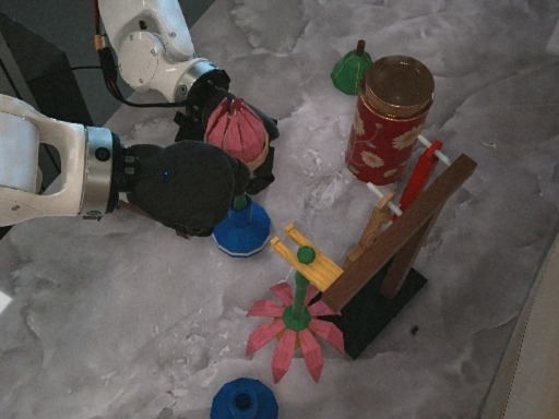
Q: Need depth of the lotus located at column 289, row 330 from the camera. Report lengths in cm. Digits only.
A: 75.5
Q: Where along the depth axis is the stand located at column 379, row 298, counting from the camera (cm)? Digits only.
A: 88.0
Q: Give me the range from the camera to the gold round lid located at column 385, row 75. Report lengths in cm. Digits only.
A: 83.6
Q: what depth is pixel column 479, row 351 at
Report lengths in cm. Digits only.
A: 85.5
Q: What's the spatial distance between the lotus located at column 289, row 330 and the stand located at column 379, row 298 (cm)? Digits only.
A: 18.0
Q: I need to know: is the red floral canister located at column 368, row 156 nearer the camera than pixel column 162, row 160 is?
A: no
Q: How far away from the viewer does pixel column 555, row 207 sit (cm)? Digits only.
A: 96.8
